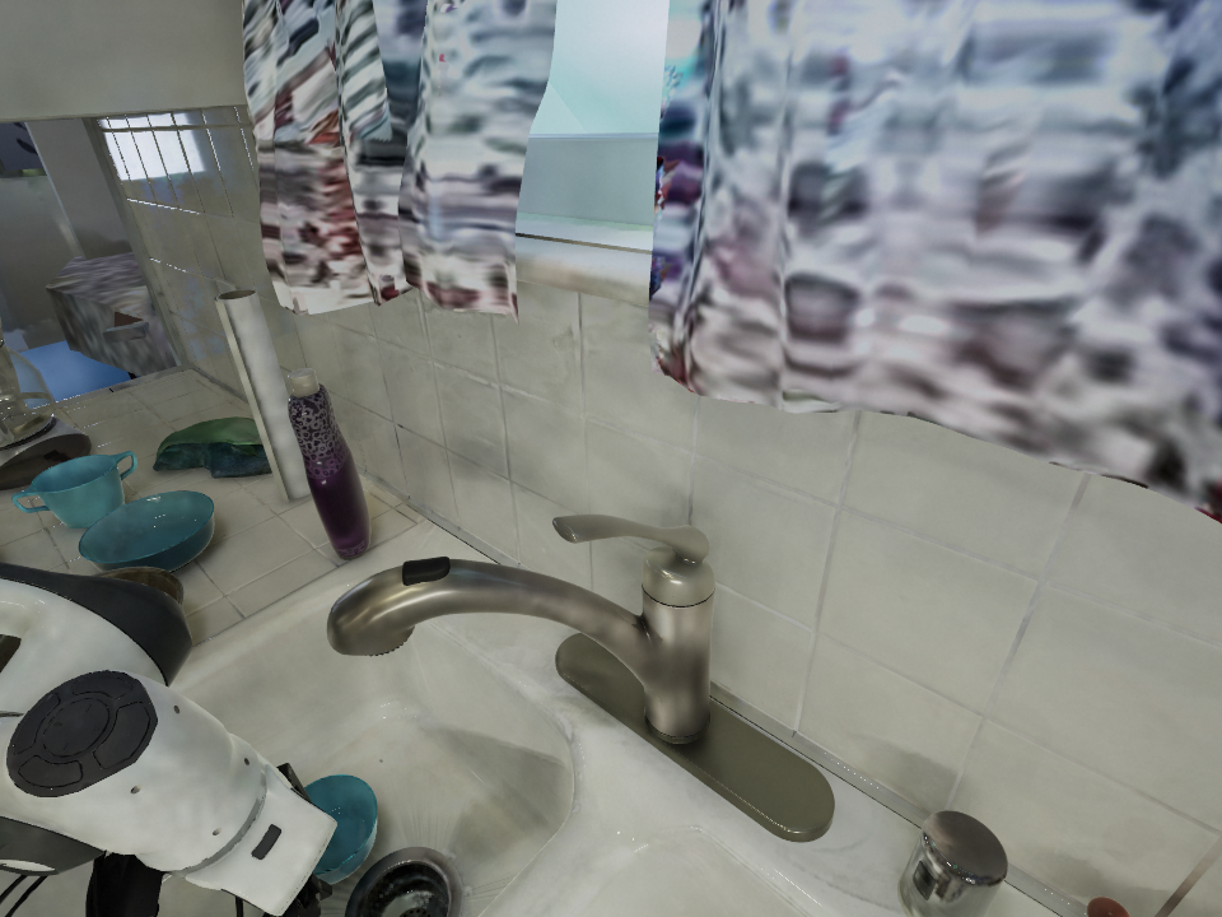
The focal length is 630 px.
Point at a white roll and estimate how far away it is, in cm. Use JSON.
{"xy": [269, 377], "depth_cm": 80.2}
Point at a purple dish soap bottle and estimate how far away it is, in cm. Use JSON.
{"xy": [323, 471], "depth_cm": 69.3}
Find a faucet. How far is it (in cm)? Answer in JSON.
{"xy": [668, 642], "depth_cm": 45.8}
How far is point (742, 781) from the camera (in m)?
0.481
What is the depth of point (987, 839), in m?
0.376
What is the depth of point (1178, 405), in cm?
23.6
